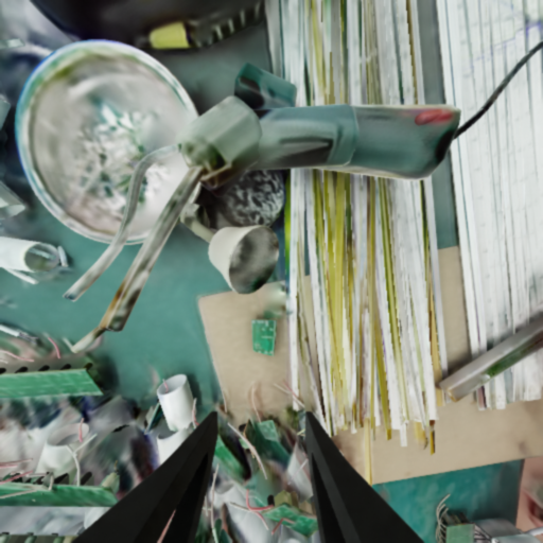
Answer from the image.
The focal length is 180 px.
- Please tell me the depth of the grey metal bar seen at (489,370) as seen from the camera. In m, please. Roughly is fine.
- 0.17 meters.
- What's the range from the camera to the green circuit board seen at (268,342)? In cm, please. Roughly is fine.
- 17 centimeters.
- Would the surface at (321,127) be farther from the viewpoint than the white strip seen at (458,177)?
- Nope.
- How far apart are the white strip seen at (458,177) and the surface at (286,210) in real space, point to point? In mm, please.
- 157 millimeters.
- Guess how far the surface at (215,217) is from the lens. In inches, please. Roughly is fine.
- 6 inches.
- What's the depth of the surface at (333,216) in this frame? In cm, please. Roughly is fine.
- 17 centimeters.
